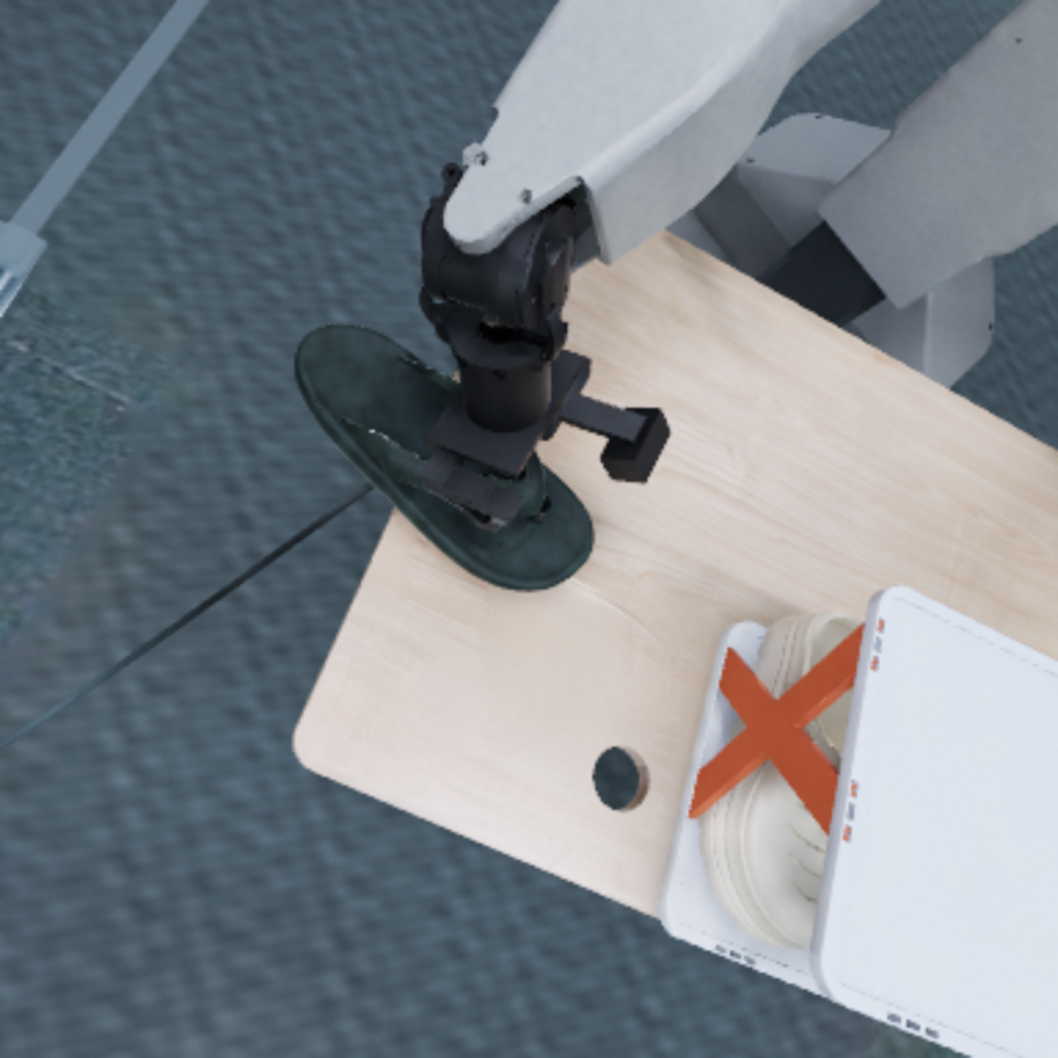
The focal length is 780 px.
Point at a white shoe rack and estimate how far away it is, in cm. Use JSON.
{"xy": [938, 883], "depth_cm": 46.6}
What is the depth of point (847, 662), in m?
0.51
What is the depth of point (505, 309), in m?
0.39
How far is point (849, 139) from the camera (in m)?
1.17
